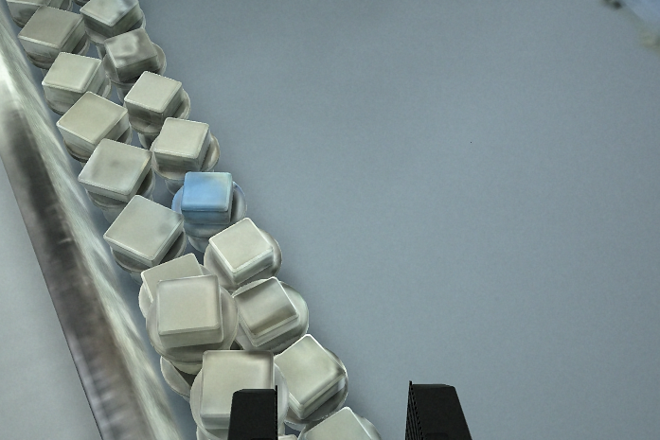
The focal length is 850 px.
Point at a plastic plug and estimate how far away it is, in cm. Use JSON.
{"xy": [135, 237], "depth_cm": 28.8}
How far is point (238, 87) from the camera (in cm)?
36.2
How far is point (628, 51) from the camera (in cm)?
36.5
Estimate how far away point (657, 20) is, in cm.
37.4
